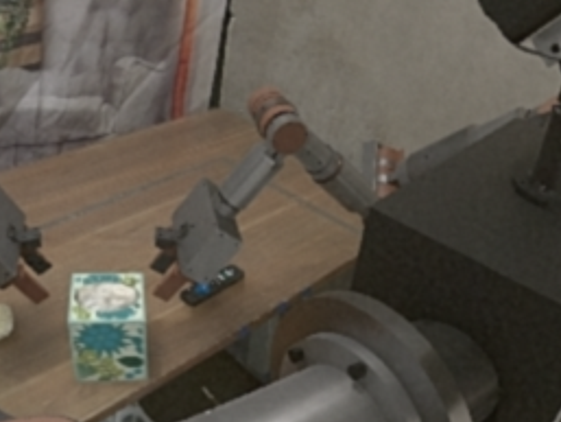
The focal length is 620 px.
real distance the surface at column 260, row 36 to the floral tissue box at column 97, row 346 = 1.10 m
real distance the surface at column 215, row 22 to the surface at column 149, row 42 = 0.23 m
lens-to-floral tissue box at column 97, row 346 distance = 0.88 m
sensor-to-surface at column 407, row 51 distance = 1.40 m
sensor-to-surface at column 243, row 186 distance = 0.83 m
nearer item, the surface at column 46, row 145 vs the surface at column 260, row 36 = the surface at column 46, row 145
